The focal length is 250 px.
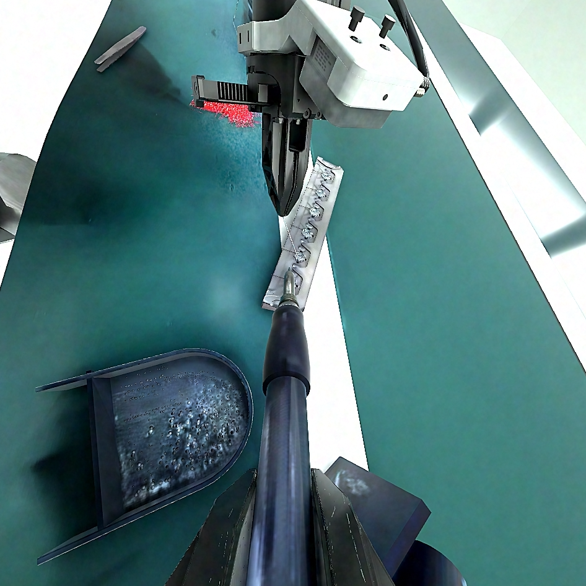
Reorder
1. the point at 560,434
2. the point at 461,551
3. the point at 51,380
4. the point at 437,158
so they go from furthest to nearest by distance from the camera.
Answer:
the point at 437,158 > the point at 560,434 > the point at 461,551 > the point at 51,380

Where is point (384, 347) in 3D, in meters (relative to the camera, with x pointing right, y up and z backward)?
(0.086, -0.051, -0.237)

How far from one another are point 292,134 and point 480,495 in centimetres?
32.3

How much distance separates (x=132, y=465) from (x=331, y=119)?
22.5 centimetres

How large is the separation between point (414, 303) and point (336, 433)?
15.5 cm

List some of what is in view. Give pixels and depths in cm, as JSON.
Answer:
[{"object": "tweezers", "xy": [114, 54], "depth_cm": 29.9}, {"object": "dark scrap tray", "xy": [146, 407], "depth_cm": 16.5}, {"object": "studded strip", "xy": [310, 250], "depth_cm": 24.1}, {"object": "soldering iron", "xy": [287, 455], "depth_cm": 7.3}]

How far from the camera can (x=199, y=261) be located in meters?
0.22

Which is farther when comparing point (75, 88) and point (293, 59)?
point (75, 88)

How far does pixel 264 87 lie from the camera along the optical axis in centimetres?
16.2

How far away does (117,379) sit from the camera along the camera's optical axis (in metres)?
0.17

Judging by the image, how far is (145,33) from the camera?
33.3cm

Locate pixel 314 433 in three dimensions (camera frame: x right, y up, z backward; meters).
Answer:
(0.016, -0.105, -0.189)

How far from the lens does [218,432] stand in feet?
0.56

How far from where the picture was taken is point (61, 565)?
130mm

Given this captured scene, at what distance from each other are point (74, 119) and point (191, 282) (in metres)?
0.21

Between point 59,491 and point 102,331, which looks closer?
point 59,491

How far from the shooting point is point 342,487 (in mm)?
151

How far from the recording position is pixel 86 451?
5.92 inches
